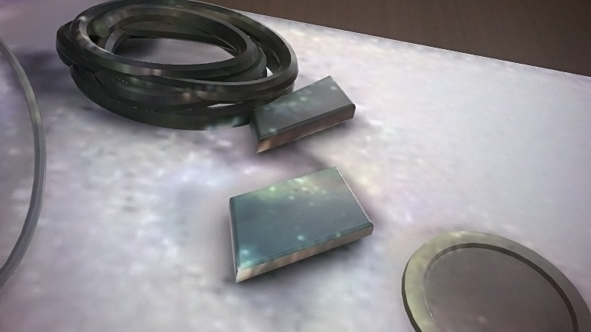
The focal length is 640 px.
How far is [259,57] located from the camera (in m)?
0.252

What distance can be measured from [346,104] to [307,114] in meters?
0.018

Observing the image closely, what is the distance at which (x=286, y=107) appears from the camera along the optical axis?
24.1 cm

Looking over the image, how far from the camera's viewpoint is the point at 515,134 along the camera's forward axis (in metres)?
0.268

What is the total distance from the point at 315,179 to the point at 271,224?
0.090 feet

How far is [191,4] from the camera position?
0.889 feet

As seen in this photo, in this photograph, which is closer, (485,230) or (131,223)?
(131,223)

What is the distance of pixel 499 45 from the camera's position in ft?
6.050

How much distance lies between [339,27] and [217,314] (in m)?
1.656

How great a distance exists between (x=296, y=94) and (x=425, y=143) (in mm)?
54

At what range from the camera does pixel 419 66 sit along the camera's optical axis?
0.297m

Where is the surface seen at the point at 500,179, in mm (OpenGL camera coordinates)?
(78, -5, -244)

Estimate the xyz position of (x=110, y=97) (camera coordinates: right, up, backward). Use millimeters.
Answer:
(-66, 24, -229)

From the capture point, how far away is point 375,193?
22.7 cm

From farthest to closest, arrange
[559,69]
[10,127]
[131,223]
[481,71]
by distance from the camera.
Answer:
[559,69]
[481,71]
[10,127]
[131,223]

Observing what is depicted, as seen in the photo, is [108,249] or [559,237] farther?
[559,237]

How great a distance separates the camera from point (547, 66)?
1798 mm
